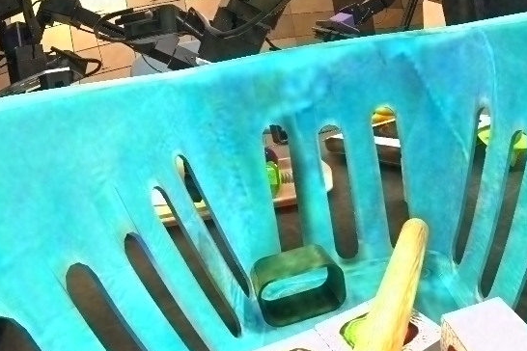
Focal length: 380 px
(1) Range to the green band?
Solution: 18.5 cm
(2) Across, is the green band bigger than 2 cm?
Solution: yes
